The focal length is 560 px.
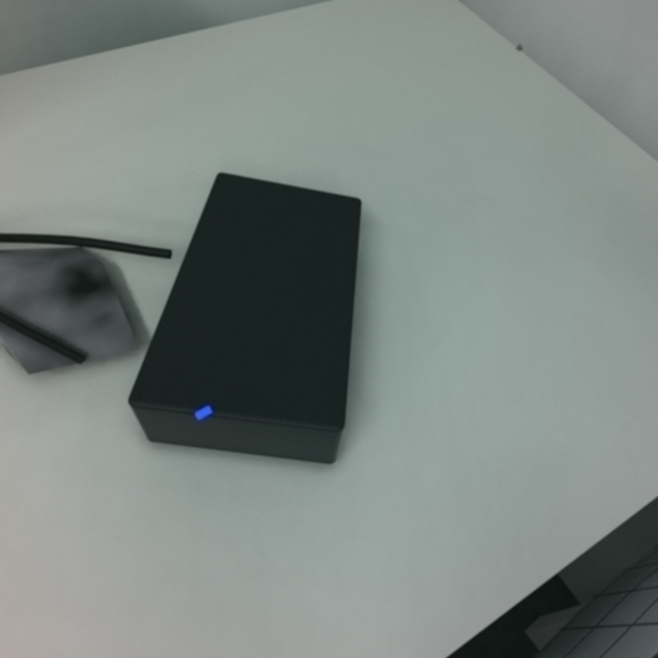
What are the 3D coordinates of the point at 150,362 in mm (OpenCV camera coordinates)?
(-104, 20, 329)

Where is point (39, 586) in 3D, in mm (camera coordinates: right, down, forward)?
(-161, 143, 313)

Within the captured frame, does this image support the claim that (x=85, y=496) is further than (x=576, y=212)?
No

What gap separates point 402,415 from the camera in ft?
1.267

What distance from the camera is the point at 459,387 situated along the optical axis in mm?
401

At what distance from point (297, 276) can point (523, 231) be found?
22.7 centimetres

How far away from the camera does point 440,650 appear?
313mm

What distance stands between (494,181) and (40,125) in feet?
1.355

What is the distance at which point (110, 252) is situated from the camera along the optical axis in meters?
0.438

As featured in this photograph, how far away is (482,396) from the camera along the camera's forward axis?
15.72 inches

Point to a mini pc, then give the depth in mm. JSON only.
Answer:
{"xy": [229, 343], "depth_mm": 340}

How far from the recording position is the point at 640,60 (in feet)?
1.725

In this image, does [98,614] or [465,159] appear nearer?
[98,614]

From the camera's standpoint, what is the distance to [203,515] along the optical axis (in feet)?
1.117

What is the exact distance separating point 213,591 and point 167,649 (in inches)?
1.41

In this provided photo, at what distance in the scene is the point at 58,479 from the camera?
34.4 cm

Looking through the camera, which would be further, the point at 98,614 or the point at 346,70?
the point at 346,70

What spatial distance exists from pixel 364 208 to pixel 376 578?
29.3 cm
